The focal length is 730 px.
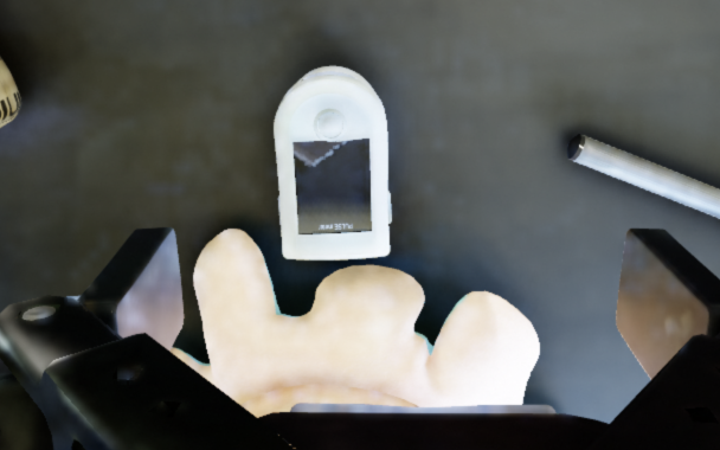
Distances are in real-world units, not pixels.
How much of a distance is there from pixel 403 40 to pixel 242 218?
0.288 feet

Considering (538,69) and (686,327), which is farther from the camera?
(538,69)

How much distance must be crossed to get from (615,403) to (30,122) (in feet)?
0.828

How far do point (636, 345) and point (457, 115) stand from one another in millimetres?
140

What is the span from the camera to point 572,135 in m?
0.261

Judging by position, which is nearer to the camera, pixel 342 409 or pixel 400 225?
pixel 342 409

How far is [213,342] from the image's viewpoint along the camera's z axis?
10.11 inches

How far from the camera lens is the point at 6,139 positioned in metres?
0.261

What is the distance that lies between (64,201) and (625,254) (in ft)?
0.680

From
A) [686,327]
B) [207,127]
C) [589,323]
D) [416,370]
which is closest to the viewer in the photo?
[686,327]

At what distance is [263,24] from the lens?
247 mm

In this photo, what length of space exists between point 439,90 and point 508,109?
26mm

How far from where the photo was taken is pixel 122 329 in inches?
4.29

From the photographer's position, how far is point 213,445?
6.2 cm

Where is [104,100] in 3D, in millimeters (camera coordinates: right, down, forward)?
(-90, -44, 256)

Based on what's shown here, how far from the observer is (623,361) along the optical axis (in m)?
0.293

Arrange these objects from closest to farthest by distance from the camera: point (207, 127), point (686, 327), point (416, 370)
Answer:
point (686, 327) < point (416, 370) < point (207, 127)

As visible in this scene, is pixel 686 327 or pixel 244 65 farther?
pixel 244 65

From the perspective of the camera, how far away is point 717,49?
0.820ft

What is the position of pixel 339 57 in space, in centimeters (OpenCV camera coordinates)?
(-0.7, -5.8, 25.1)

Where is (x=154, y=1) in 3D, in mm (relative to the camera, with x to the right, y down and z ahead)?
(-69, -75, 244)

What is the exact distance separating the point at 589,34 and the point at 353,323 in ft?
0.417

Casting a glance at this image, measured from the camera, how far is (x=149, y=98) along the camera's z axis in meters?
0.256
